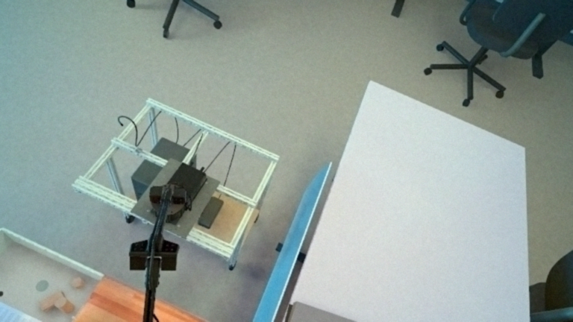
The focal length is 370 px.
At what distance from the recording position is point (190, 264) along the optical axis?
1.678 metres

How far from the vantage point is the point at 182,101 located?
7.123 ft

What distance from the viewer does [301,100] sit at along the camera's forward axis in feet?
7.809

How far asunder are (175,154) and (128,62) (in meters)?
1.095

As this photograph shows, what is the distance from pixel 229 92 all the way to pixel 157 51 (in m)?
0.541

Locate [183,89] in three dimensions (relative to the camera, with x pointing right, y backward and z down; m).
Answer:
(-0.619, -2.225, -0.434)

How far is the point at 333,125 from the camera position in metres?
2.324

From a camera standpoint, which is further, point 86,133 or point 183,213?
point 86,133

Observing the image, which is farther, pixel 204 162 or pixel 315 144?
pixel 315 144

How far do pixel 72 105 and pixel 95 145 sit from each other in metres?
0.301

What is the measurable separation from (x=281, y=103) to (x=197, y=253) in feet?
3.546

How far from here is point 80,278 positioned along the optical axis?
1123 mm

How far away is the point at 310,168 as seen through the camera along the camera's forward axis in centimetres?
211.0

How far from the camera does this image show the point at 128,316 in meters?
1.040

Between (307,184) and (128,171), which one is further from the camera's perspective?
(307,184)

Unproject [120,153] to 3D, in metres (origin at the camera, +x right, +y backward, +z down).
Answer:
(-0.857, -1.905, -0.040)

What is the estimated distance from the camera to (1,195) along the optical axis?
1.664 m

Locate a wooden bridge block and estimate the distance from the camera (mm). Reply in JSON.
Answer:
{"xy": [48, 302], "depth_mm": 1069}
